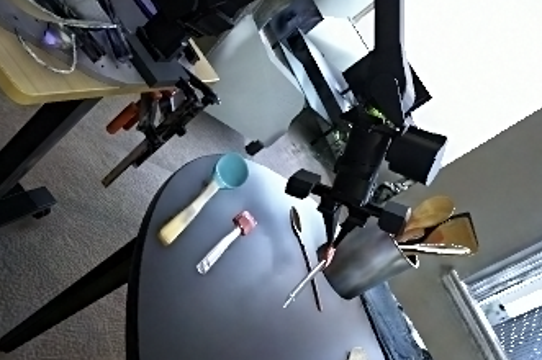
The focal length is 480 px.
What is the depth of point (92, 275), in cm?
101.5
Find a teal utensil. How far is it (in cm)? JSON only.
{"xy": [225, 171], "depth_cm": 82.1}
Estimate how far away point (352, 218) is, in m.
0.724
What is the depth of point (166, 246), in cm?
60.0
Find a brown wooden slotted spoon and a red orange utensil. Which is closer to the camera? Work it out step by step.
Brown wooden slotted spoon: at (429, 247), depth ~ 88.7 cm
Red orange utensil: at (328, 254), depth ~ 74.7 cm
Comparison: 74.7 < 88.7
Closer: red orange utensil
